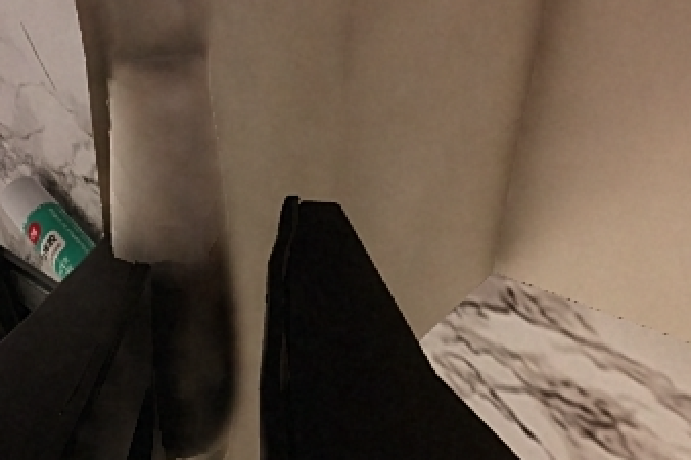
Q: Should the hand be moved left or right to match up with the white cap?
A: Left.
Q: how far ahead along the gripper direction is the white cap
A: 12.0 inches.
